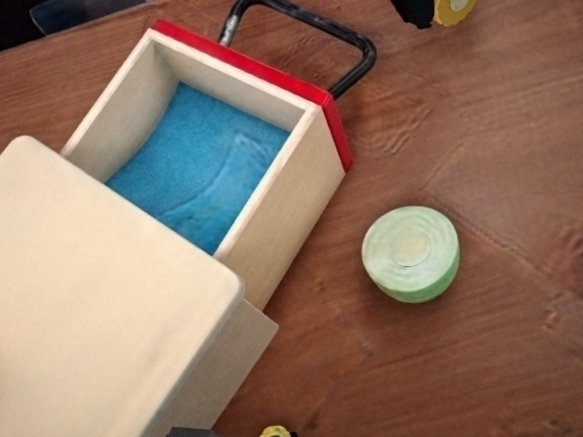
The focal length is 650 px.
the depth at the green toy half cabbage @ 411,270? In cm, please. 33.4
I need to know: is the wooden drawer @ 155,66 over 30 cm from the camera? yep
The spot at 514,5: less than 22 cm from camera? nope
